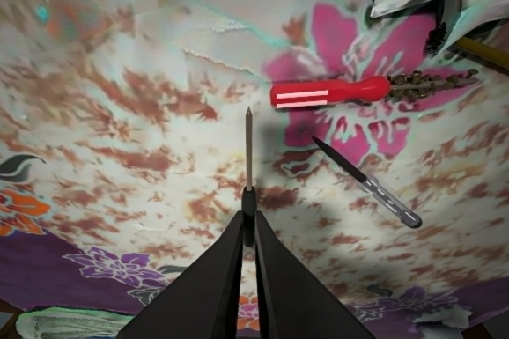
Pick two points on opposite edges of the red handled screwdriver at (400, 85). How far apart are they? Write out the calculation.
Actual size ≈ 10.6 cm
Edge pixels: (270, 96), (479, 79)
Apparent size = √((479 − 270)² + (96 − 79)²) = 210 px
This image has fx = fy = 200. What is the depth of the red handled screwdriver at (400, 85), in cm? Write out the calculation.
Distance from the camera = focal length × actual size ÷ apparent size = 200 × 10.6 ÷ 210 = 10.1 cm
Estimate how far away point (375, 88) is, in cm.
9.8
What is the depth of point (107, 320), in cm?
31.9
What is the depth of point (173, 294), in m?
0.048
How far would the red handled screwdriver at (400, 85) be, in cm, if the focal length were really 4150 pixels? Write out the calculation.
Distance from the camera = focal length × actual size ÷ apparent size = 4150 × 10.6 ÷ 210 = 209.5 cm
